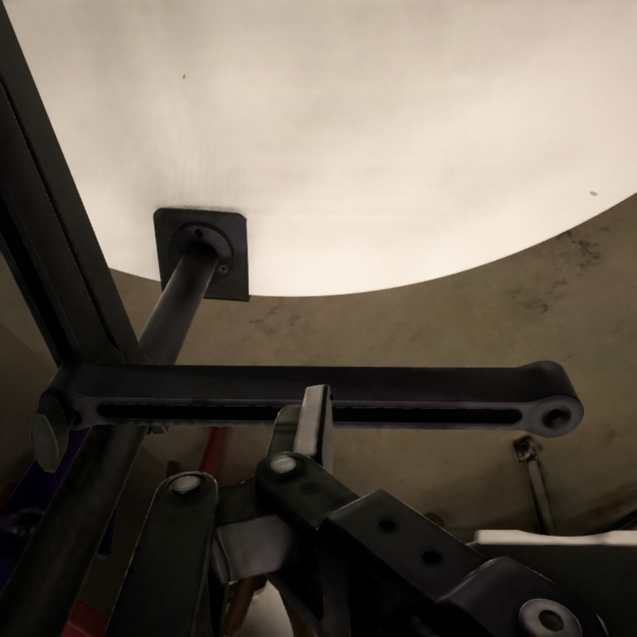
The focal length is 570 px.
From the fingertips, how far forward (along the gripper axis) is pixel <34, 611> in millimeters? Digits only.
6
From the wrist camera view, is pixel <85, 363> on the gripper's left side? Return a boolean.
true
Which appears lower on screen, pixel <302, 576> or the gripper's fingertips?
pixel <302, 576>
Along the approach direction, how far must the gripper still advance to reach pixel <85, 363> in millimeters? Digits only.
91
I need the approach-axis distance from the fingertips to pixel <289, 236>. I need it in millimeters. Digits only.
318
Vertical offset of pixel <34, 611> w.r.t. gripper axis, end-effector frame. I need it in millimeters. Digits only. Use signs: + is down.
97
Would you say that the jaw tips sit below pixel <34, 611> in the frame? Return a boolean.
false
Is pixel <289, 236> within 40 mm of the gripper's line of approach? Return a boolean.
false
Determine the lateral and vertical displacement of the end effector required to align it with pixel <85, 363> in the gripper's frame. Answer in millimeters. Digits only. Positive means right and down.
(-163, 33)
